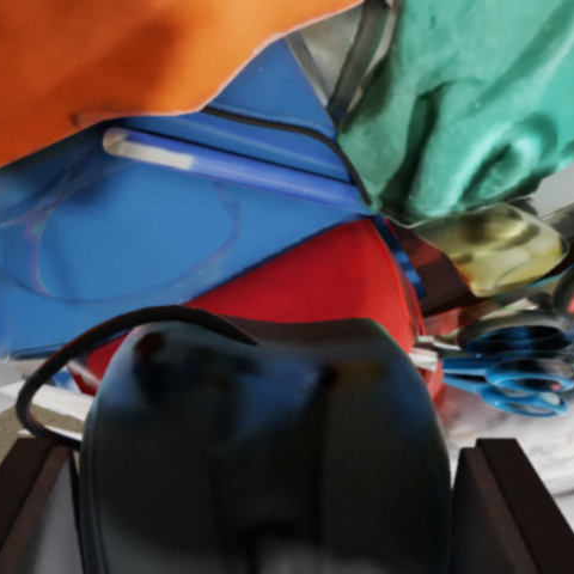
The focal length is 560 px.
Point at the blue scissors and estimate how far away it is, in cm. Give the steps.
Position in the image: (530, 396)
Opposite edges: (442, 382), (568, 389)
Apparent size = sqrt((568 - 442)**2 + (389 - 382)**2) = 126 px
Actual size ~ 5.4 cm
Distance from the camera = focal length * actual size / apparent size = 560 * 5.4 / 126 = 24.0 cm
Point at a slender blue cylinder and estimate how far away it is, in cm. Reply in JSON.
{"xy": [157, 147], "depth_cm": 23.4}
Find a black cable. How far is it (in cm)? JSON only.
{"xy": [60, 361], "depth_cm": 8.8}
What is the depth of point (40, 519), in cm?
8.1
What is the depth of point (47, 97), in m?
0.196
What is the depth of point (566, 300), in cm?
20.8
